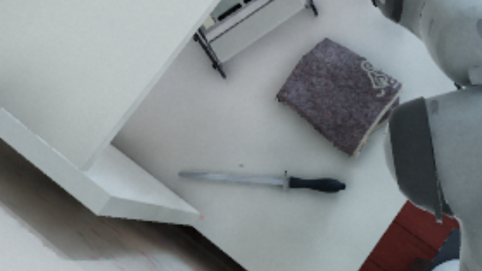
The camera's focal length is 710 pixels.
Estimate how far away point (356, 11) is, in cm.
135.6
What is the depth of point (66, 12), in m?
0.827
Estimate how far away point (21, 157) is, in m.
1.127
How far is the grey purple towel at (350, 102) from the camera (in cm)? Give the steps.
Real size ≈ 19.2 cm
Endpoints: (297, 65), (383, 125)
Size in the image = √((383 - 297)² + (125 - 65)²) = 105 px
Depth = focal length · real size / size in the image = 710 · 19.2 / 105 = 129.8 cm
